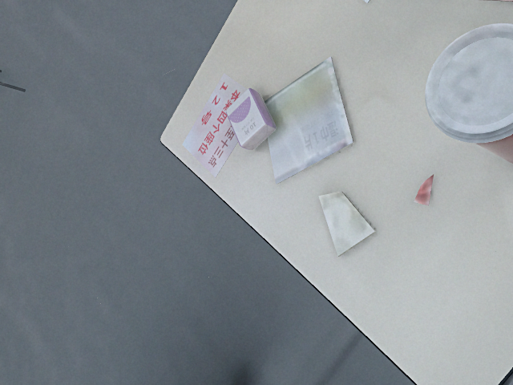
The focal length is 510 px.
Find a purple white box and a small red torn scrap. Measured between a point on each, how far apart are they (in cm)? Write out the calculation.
Purple white box: at (254, 109), depth ≈ 65.5 cm
Small red torn scrap: at (425, 198), depth ≈ 50.6 cm
Offset in the image plane ≈ 20.4 cm
Depth offset = 65.5 − 50.6 = 14.9 cm
Straight-line distance = √(offset in the image plane² + depth offset²) = √(20.4² + 14.9²) = 25.3 cm
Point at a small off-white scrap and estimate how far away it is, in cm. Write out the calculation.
Pixel: (355, 228)
Opposite edges: (339, 191), (357, 244)
Size in the image = √((357 − 339)² + (244 − 191)²) = 56 px
Actual size ≈ 6.4 cm
Depth = focal length × actual size ÷ size in the image = 510 × 6.4 ÷ 56 = 58.3 cm
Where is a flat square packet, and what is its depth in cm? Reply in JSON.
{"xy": [313, 114], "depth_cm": 61.4}
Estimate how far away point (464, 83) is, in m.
0.378
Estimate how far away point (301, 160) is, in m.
0.618
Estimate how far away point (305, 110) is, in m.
0.624
